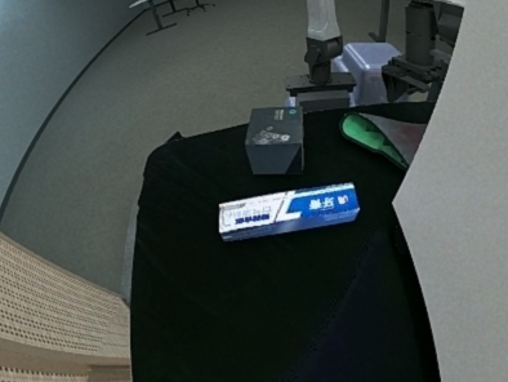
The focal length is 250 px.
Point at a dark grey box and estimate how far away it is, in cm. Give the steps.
Location: (267, 150)
Edge pixels: (244, 140), (302, 140)
Apparent size = 302 - 244 = 58 px
Real size: about 10.4 cm
Depth = focal length * real size / apparent size = 250 * 10.4 / 58 = 44.8 cm
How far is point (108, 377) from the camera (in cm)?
49.7
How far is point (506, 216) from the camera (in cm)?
13.1
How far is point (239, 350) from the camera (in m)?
0.342
